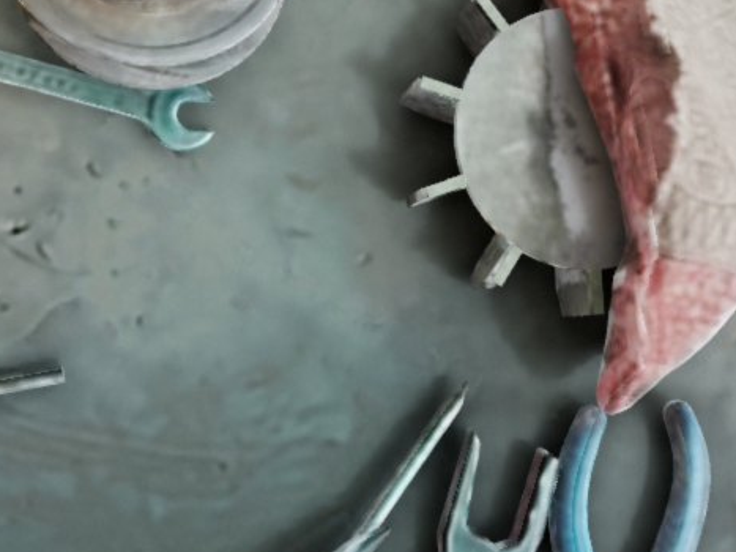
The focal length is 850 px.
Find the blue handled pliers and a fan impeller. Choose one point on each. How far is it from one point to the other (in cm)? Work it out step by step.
Blue handled pliers: pixel (687, 432), depth ≈ 29.9 cm
Fan impeller: pixel (506, 100), depth ≈ 28.4 cm
Offset in the image plane ≈ 13.2 cm
Depth offset = 29.9 − 28.4 = 1.5 cm
Total distance = √(offset in the image plane² + depth offset²) = √(13.2² + 1.5²) = 13.3 cm
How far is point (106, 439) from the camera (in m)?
0.274
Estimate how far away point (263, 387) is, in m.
0.285
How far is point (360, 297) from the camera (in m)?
0.294
